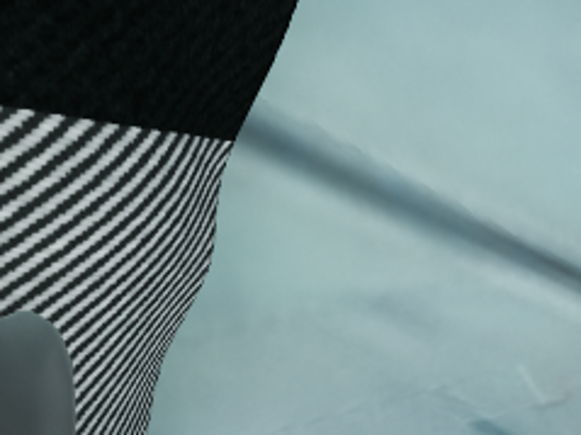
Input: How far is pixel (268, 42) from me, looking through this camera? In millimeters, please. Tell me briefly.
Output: From where the picture was taken, pixel (268, 42) is about 288 mm away.
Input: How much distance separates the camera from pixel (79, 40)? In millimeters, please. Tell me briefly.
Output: Measured from the camera, pixel (79, 40) is 256 mm away.
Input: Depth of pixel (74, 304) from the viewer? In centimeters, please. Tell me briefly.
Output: In this image, the depth of pixel (74, 304) is roughly 26.9 cm.
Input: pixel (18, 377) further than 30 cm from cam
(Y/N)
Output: N
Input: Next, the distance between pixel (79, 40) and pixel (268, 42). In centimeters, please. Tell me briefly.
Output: Measured in 3D, the distance from pixel (79, 40) to pixel (268, 42) is 4.3 cm.
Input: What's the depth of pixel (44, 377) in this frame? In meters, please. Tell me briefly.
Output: The estimated depth of pixel (44, 377) from the camera is 0.133 m.
